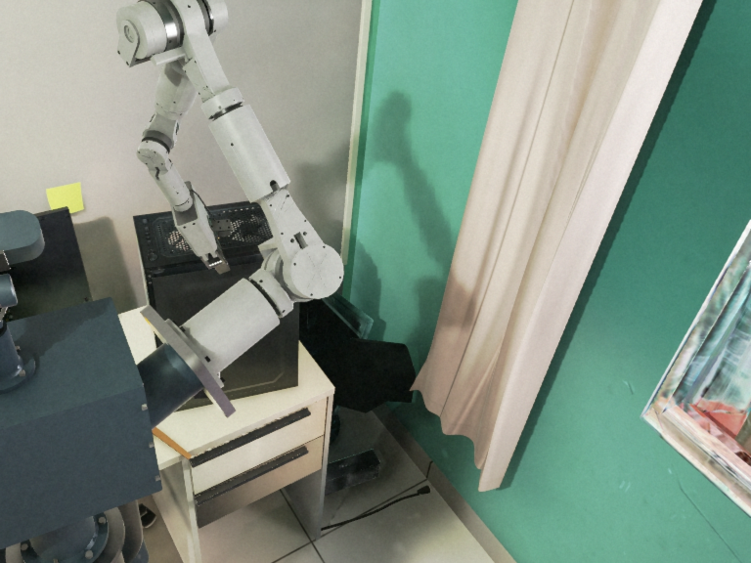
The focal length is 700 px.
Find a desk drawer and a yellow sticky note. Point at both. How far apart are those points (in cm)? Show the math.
Desk drawer: pixel (234, 496), depth ≈ 178.2 cm
Yellow sticky note: pixel (54, 195), depth ≈ 162.7 cm
Offset in the image plane ≈ 84.0 cm
Depth offset = 178.2 - 162.7 = 15.5 cm
Distance = √(offset in the image plane² + depth offset²) = √(84.0² + 15.5²) = 85.4 cm
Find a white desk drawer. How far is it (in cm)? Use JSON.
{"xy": [233, 452], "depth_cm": 166.0}
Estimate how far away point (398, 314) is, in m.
2.247
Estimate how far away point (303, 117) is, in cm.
189.9
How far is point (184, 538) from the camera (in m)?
1.932
